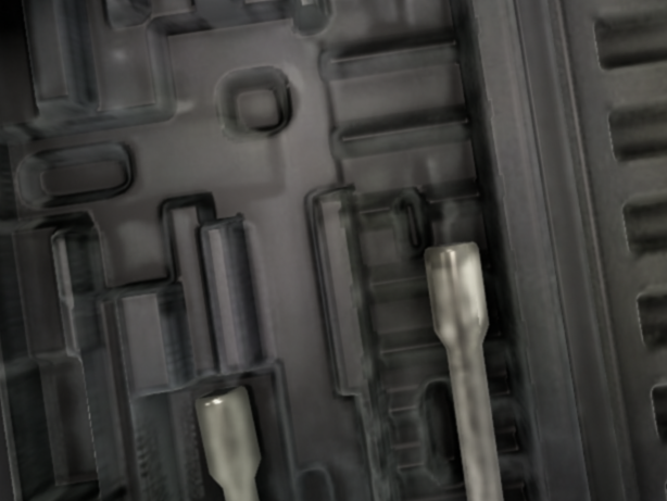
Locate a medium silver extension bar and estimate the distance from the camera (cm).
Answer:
[466,283], 13.8 cm

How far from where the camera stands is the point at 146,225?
0.15 meters

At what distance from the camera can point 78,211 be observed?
15.4 centimetres

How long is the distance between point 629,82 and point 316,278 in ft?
0.26

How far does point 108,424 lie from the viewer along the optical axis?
14.8cm

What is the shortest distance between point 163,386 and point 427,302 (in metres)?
0.06

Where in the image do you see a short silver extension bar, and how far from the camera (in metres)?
(237, 460), 0.150 metres

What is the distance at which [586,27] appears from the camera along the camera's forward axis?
0.487 feet

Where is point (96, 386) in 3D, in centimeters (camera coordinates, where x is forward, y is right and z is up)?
(14.6, -4.8, -2.8)

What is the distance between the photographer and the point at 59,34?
143mm

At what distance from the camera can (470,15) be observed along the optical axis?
0.464 feet

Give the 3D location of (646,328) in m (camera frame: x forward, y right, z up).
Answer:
(0.155, 0.070, -0.017)

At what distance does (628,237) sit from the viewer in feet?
0.51

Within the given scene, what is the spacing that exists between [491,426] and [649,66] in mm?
84

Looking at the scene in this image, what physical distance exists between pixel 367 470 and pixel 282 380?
2.6cm

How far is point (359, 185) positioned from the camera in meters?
0.15
